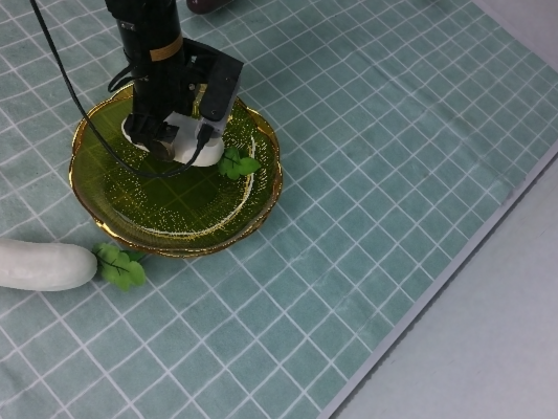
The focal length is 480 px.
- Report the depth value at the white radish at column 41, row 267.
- 48.1 centimetres.
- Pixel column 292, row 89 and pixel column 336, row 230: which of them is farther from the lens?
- Pixel column 292, row 89.
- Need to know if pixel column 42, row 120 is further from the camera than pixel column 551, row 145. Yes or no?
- No.
